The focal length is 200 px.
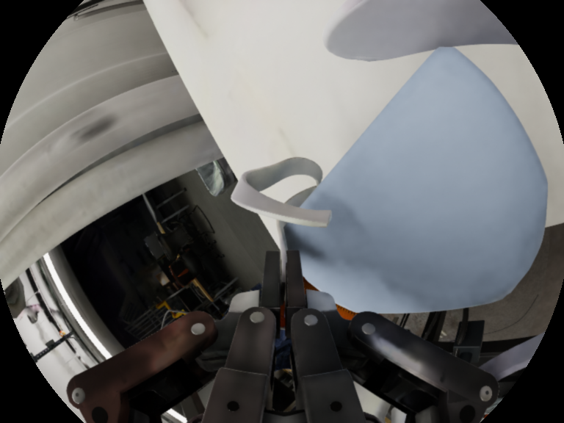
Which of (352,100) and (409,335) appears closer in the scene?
(409,335)

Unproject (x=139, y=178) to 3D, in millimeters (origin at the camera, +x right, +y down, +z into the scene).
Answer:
(-457, -105, 520)

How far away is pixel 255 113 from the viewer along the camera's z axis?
10.14 inches

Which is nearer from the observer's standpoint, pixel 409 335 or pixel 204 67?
pixel 409 335

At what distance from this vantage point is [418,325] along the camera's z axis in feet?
3.817

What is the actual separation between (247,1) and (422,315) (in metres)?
1.785

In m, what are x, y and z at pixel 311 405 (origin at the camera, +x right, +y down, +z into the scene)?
(0.006, 0.040, 0.027)

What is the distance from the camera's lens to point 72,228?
0.374 meters

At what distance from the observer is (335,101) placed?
17.5cm

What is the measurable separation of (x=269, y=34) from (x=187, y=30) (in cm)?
23.1

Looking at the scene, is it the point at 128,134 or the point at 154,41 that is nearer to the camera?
the point at 128,134

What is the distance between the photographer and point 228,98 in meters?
0.277

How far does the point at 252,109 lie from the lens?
25.7 cm

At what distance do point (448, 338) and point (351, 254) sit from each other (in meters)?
1.879

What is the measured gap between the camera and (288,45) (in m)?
0.166

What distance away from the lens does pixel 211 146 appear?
0.678 m

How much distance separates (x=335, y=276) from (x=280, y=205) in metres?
0.061

